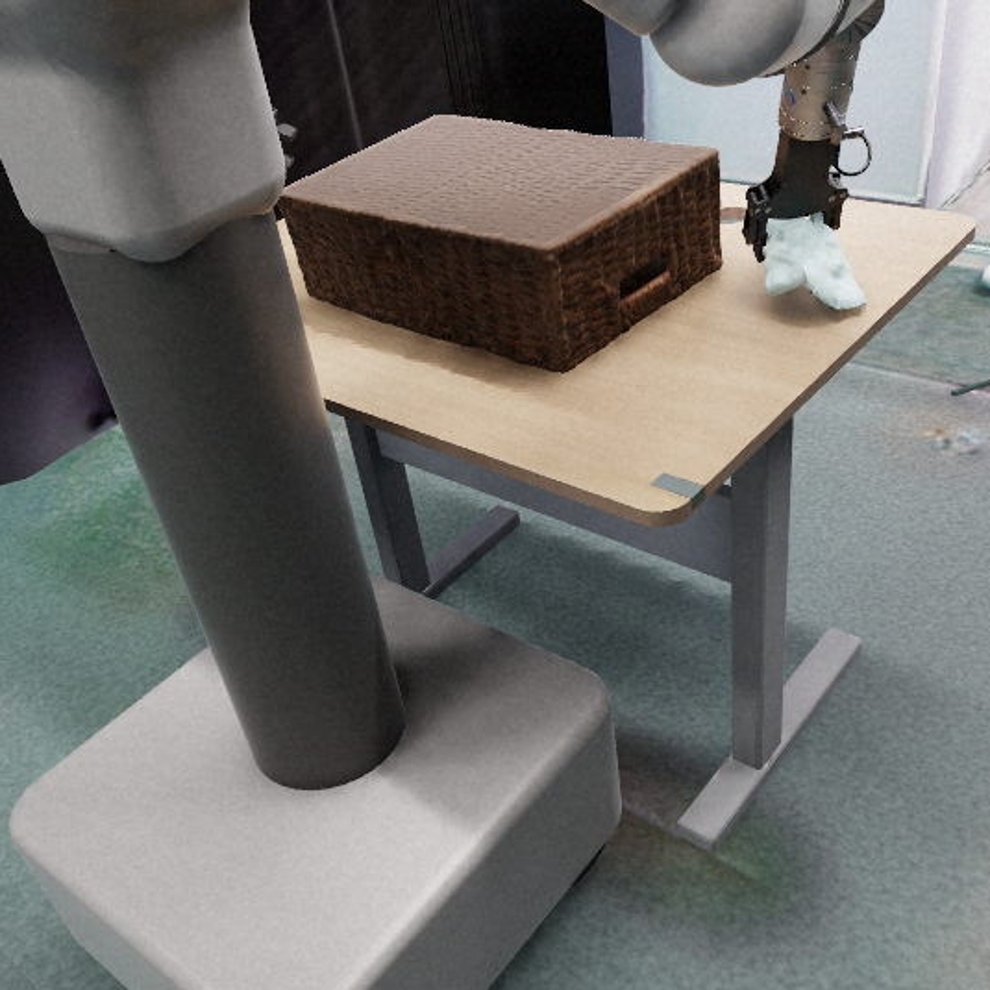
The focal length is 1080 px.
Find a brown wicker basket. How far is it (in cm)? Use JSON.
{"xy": [546, 221], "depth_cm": 97.0}
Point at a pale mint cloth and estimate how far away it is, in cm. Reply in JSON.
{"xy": [809, 239], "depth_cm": 101.1}
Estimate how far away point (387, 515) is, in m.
1.560
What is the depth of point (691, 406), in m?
0.922
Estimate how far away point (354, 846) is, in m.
1.040
